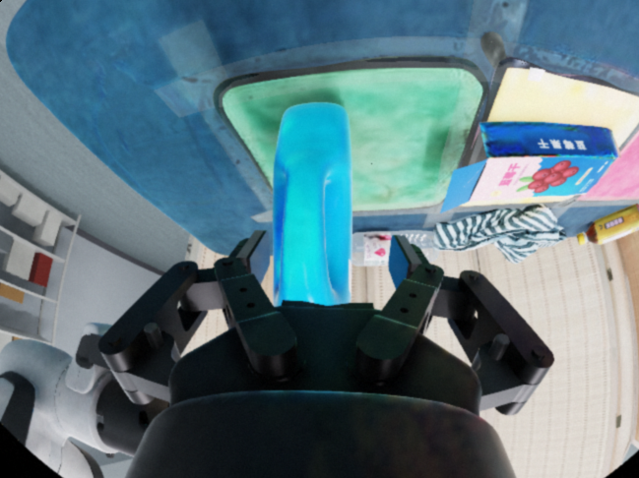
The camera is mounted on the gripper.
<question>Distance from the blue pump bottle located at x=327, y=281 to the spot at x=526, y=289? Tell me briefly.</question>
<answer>About 971 mm, straight-line.</answer>
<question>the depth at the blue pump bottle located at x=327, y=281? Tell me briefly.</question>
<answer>Looks like 182 mm.</answer>
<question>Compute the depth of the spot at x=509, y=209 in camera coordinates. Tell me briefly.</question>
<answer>Depth: 447 mm.</answer>
